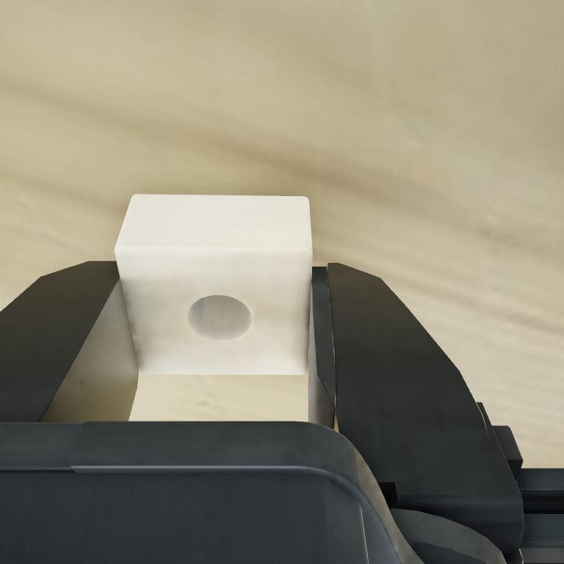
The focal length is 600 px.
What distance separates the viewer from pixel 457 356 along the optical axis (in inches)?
6.21

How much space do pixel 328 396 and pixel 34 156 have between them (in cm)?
8.7

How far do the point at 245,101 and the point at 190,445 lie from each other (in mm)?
94

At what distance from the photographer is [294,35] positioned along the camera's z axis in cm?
10.6

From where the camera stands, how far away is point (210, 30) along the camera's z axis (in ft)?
0.346

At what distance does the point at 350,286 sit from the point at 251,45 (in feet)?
0.161

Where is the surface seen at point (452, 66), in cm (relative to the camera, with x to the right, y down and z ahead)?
(3.1, -3.9, 10.9)

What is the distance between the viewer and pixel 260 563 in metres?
0.025

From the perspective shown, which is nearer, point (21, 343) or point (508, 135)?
point (21, 343)

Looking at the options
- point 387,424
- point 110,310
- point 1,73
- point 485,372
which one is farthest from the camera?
point 485,372

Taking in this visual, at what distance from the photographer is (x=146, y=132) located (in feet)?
0.387

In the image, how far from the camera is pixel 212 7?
4.06 inches

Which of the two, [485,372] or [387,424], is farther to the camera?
[485,372]

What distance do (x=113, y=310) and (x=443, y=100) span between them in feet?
0.236

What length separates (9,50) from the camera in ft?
0.354

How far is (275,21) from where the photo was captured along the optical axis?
10.4 centimetres

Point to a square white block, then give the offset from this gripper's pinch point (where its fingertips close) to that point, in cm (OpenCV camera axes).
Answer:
(201, 288), offset (-0.2, -0.5, -1.0)

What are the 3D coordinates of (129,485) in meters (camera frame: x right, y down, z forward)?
(-0.007, 0.010, 0.029)
